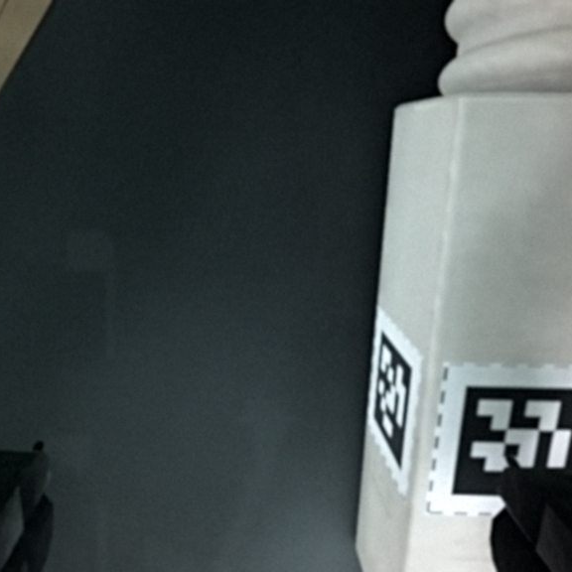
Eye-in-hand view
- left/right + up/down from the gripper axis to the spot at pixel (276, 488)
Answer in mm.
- 5 millimeters right, 28 millimeters down
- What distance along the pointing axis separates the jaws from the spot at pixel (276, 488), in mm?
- 42 millimeters
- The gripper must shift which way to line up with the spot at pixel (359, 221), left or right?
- right
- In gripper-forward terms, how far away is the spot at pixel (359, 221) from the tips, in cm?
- 4.2 centimeters
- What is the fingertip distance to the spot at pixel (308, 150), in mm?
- 65 millimeters
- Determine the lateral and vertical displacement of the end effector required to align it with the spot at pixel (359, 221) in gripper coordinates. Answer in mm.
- 20 millimeters right, 34 millimeters up
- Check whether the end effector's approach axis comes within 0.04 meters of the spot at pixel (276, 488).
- yep
